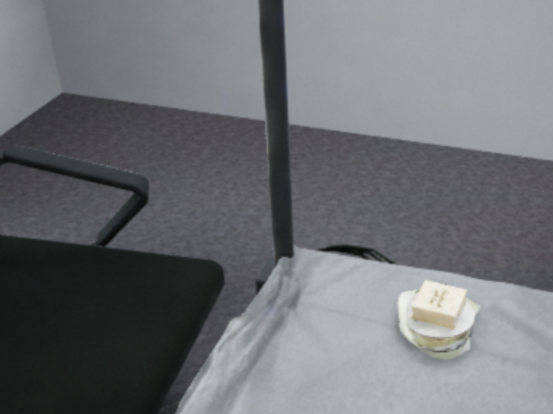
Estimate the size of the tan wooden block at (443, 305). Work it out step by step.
Actual size ~ 5.6 cm
Endpoints: (415, 298), (463, 310)
Size in pixels = sqrt((463 - 415)**2 + (310 - 298)**2) = 49 px
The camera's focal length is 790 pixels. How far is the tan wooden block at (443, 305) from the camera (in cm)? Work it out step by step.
Distance from the camera = focal length * actual size / size in pixels = 790 * 5.6 / 49 = 90.3 cm
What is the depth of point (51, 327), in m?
1.285
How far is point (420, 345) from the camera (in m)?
0.871
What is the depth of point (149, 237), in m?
2.317
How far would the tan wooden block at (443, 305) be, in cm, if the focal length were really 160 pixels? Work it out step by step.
Distance from the camera = focal length * actual size / size in pixels = 160 * 5.6 / 49 = 18.3 cm
